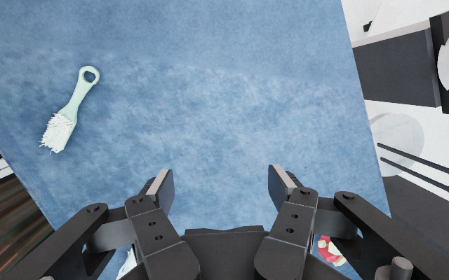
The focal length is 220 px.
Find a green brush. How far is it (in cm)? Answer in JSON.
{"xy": [52, 134], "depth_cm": 37.1}
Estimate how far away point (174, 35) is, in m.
0.354
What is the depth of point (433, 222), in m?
0.594
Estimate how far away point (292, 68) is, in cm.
37.4
